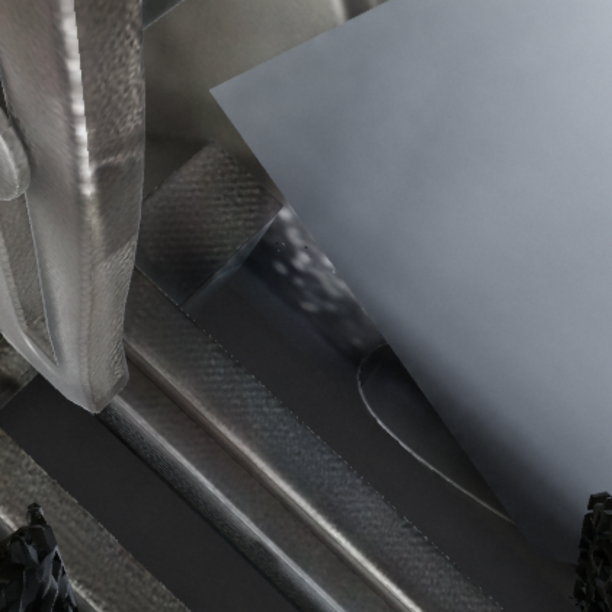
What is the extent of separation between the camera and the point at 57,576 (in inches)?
3.82

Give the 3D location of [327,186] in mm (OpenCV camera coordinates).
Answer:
(10, -55, 402)

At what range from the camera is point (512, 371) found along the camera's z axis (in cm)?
41.3

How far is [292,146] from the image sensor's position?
0.397 metres

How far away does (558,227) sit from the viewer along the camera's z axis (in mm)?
331

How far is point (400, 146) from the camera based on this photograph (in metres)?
0.353

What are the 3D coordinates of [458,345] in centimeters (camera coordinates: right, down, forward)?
(7.3, 1.8, 42.6)

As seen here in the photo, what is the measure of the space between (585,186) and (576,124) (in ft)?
0.086

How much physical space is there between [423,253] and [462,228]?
3.2 centimetres

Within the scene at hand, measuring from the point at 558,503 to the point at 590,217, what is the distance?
20.4 cm

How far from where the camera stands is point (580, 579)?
0.340ft

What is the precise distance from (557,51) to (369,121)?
0.094m

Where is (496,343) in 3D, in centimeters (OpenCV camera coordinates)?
(8.7, 1.7, 40.6)

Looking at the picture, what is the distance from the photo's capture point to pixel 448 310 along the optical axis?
0.411m

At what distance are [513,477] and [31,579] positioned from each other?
16.57 inches

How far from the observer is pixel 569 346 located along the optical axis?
0.376 meters

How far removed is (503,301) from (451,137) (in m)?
0.085

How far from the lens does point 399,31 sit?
31.1 cm
